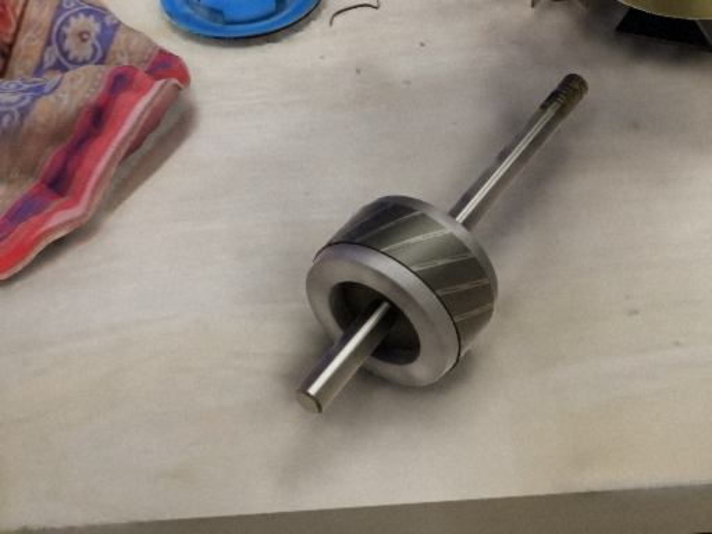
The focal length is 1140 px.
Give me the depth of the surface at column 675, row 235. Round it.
33 centimetres
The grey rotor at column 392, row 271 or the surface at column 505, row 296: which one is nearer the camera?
The grey rotor at column 392, row 271
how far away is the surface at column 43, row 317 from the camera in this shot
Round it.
32 centimetres
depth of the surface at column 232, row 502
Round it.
28 centimetres
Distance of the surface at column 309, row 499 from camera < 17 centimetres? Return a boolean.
False
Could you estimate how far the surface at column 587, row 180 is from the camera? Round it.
35 centimetres
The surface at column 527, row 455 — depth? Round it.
28 centimetres
